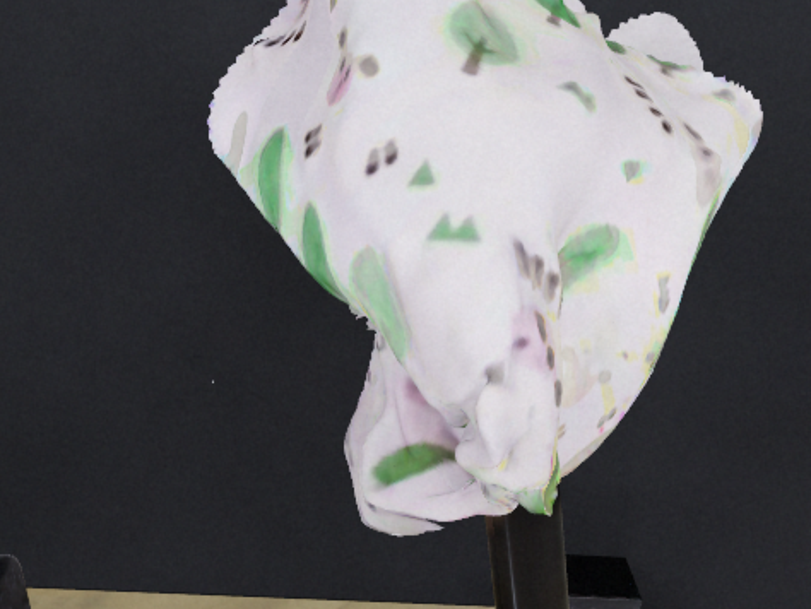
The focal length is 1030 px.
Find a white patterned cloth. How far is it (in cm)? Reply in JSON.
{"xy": [515, 272], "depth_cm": 14.6}
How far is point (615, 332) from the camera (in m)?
0.198
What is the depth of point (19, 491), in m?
0.510
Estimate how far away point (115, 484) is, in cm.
50.9
